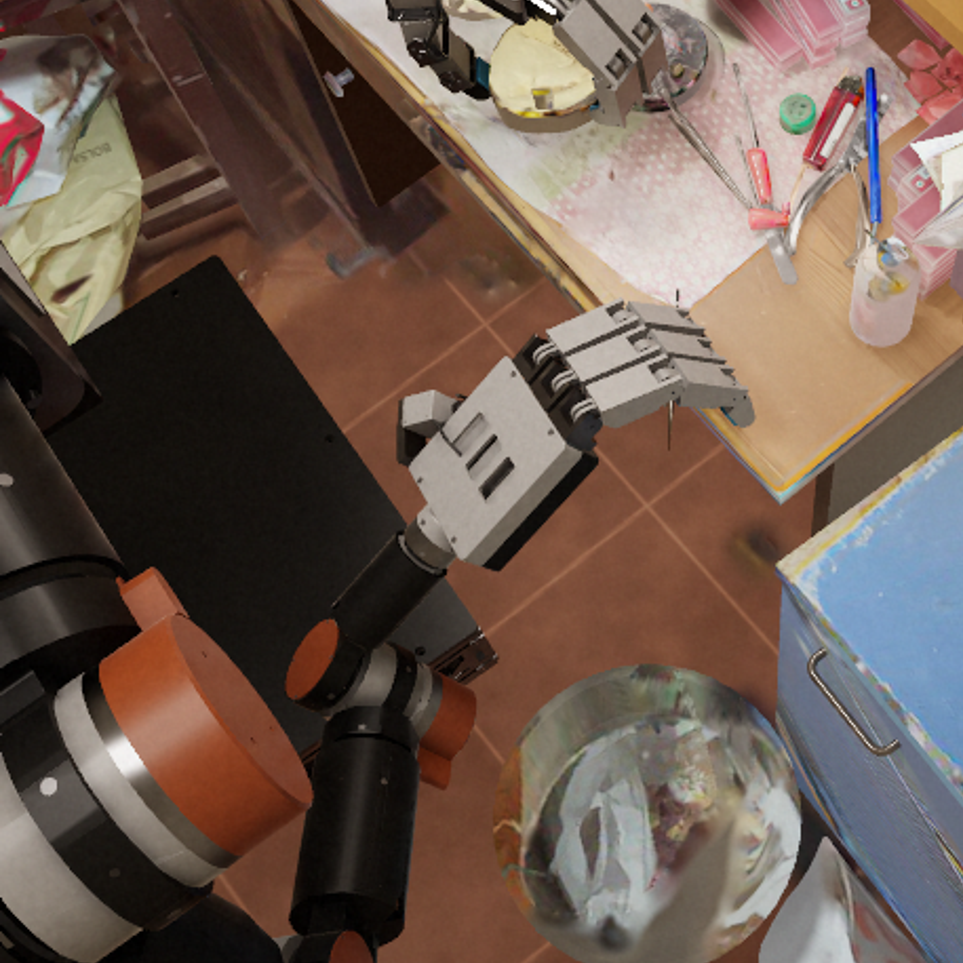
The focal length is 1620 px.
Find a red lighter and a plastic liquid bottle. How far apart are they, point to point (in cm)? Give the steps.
Red lighter: pixel (833, 123), depth ≈ 130.4 cm
Plastic liquid bottle: pixel (898, 291), depth ≈ 116.4 cm
Gap in the image plane ≈ 15.5 cm
Depth gap = 130.4 - 116.4 = 14.0 cm
Distance = √(gap in the image plane² + depth gap²) = √(15.5² + 14.0²) = 20.9 cm
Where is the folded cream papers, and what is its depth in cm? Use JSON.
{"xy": [959, 169], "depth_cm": 122.0}
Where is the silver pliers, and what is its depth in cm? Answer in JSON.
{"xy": [856, 144], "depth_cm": 130.4}
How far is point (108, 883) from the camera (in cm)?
75.7
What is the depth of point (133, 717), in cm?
76.4
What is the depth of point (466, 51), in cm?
122.7
